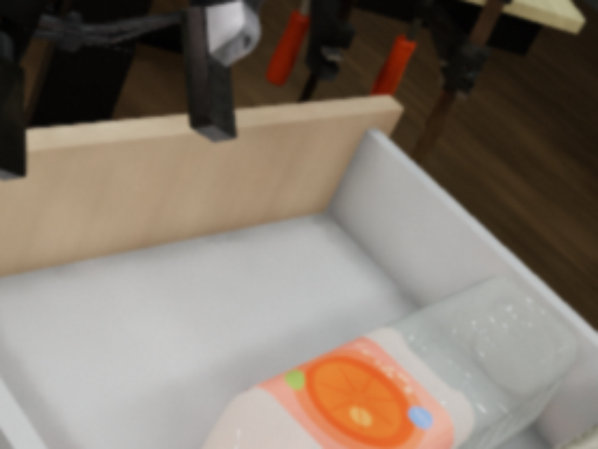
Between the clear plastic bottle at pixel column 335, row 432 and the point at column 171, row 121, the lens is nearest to the clear plastic bottle at pixel column 335, row 432.
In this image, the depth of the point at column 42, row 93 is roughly 1150 mm.
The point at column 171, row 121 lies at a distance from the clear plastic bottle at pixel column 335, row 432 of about 231 mm.
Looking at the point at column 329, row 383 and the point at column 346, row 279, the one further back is the point at column 346, row 279.
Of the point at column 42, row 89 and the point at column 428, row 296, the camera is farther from the point at column 42, row 89.
